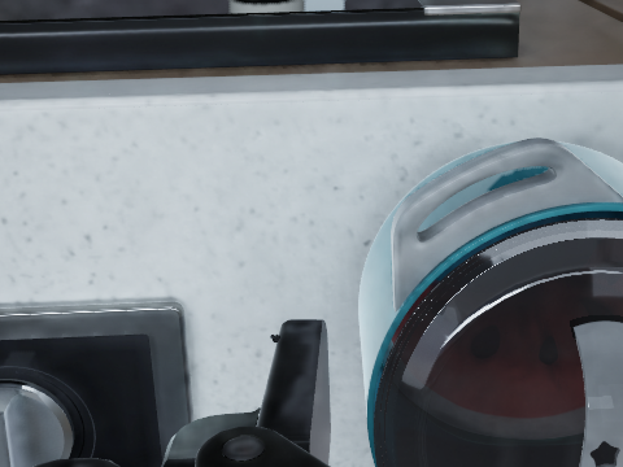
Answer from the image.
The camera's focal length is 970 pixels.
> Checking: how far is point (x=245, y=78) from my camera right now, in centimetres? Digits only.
32.7
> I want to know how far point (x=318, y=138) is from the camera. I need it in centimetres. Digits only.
31.0
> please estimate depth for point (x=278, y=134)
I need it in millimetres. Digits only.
309
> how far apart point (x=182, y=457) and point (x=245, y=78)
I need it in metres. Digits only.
0.218
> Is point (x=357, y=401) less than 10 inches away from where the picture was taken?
no
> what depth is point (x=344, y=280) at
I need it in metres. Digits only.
0.328
